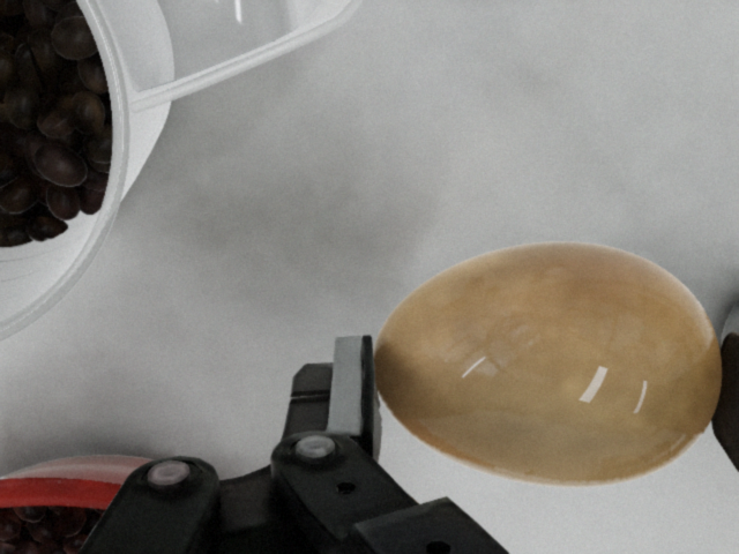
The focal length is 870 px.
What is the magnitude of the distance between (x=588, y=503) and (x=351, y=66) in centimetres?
14.5

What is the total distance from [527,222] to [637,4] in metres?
0.060

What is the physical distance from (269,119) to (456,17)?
0.172ft

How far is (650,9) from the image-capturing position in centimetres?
21.0

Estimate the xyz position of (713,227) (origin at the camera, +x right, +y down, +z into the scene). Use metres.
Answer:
(0.091, -0.013, 0.229)

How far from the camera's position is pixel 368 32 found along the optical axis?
21.1 cm

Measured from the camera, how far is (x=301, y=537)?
0.112m

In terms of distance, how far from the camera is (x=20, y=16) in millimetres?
183

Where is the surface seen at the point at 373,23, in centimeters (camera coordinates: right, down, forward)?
(0.1, -6.2, 21.0)

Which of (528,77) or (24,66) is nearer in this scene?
(24,66)

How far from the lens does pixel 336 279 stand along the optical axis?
9.14 inches

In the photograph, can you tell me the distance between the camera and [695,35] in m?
0.213

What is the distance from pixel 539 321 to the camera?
140 mm

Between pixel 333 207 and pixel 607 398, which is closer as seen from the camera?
pixel 607 398

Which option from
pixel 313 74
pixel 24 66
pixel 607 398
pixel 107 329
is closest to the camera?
pixel 607 398

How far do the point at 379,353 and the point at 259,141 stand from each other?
0.278 ft

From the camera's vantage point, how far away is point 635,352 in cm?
13.8
